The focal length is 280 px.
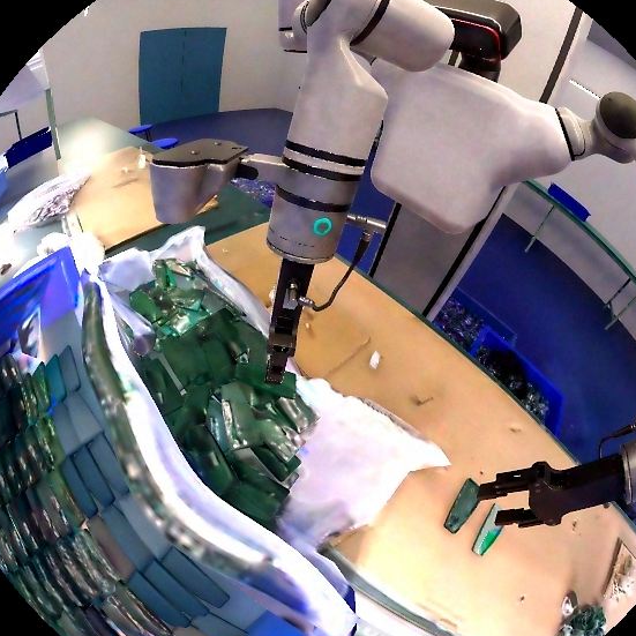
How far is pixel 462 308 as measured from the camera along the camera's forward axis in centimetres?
142.6

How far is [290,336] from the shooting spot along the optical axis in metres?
0.244

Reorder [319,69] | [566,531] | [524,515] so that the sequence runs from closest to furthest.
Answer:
[319,69]
[524,515]
[566,531]

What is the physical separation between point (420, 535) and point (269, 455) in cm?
21.2

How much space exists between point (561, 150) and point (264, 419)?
1.701ft

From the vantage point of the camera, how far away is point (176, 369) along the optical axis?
0.310m

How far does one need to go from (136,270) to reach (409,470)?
470 mm

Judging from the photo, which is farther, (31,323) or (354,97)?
(31,323)

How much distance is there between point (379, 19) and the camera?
0.089 meters

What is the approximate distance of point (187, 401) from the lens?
0.969ft

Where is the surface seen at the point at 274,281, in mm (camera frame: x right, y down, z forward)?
(-76, -64, 481)

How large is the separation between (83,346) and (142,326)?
11.5cm

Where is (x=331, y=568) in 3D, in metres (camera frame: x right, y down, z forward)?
(0.009, 0.231, 0.186)

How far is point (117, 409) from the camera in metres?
0.175

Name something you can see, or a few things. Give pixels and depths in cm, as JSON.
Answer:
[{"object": "white plastic bag", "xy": [372, 463], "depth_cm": 30.7}, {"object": "dark green rectangular slab", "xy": [219, 357], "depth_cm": 34.3}]

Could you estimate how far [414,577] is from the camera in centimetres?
21.5

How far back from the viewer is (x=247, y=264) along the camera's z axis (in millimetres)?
498

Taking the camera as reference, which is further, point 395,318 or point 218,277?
point 395,318
